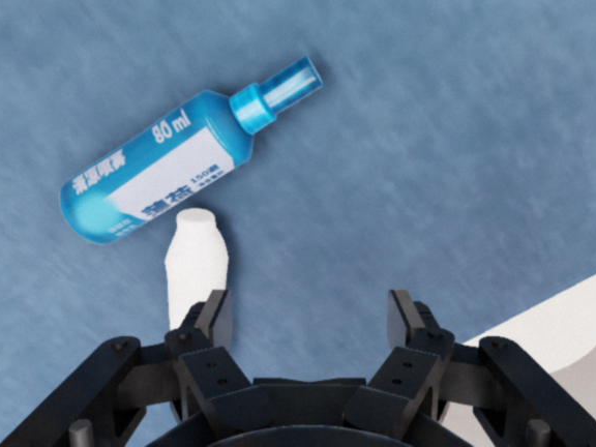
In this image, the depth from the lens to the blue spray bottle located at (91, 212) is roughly 0.28 meters.
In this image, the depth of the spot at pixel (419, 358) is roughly 0.14 meters.
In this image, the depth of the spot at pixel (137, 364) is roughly 0.15 meters.
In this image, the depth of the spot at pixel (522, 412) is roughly 0.13 meters.
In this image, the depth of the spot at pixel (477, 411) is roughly 0.16 meters.
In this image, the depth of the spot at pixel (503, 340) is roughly 0.15 meters.
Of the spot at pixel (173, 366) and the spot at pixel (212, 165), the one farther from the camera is the spot at pixel (212, 165).
